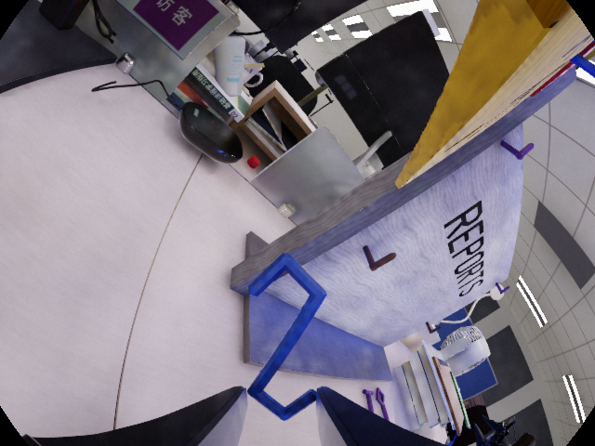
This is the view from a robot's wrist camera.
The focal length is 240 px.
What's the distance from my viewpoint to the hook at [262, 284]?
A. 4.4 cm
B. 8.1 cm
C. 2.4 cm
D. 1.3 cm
B
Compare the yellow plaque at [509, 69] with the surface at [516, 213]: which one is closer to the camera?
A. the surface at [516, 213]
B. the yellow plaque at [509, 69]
B
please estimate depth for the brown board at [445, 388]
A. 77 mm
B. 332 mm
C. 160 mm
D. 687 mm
B
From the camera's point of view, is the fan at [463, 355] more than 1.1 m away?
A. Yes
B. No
B
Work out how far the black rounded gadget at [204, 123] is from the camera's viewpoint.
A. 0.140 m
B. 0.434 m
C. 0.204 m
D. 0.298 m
D
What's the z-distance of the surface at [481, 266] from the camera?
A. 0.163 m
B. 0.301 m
B
